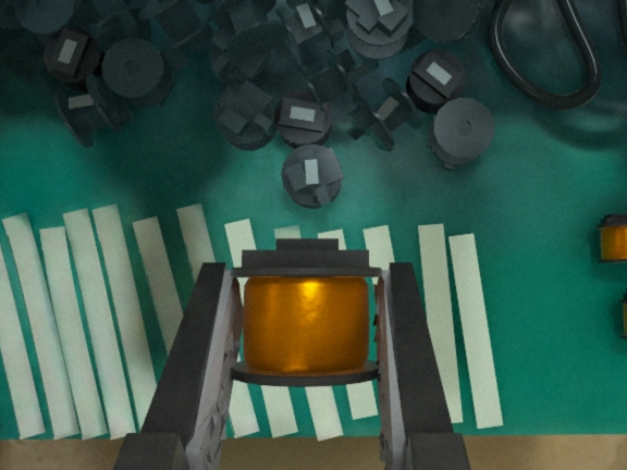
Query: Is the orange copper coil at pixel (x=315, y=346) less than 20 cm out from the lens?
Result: Yes.
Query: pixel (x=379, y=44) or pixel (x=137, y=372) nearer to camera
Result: pixel (x=379, y=44)
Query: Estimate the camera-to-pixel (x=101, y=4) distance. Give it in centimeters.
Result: 30.9
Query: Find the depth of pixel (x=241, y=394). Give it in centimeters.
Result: 31.2
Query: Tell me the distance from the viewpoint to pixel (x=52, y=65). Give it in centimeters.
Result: 30.8
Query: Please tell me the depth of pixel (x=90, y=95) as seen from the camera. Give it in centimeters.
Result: 29.8
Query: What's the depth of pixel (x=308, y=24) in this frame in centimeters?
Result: 29.6
